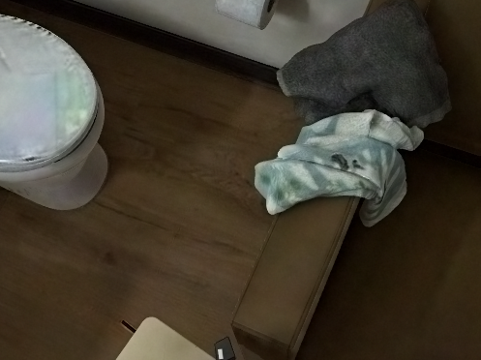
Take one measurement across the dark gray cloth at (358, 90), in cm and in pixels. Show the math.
Physical size ≈ 23.0 cm
Endpoints: (305, 121), (436, 47)
Apparent size = √((436 − 305)² + (121 − 47)²) = 150 px
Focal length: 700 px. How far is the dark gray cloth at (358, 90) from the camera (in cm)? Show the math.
Distance = focal length × physical size / apparent size = 700 × 23.0 / 150 = 107.3 cm
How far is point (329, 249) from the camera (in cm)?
108.3
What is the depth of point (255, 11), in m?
1.457
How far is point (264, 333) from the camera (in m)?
1.060
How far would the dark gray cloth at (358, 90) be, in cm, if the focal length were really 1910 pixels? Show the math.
Distance = focal length × physical size / apparent size = 1910 × 23.0 / 150 = 292.9 cm
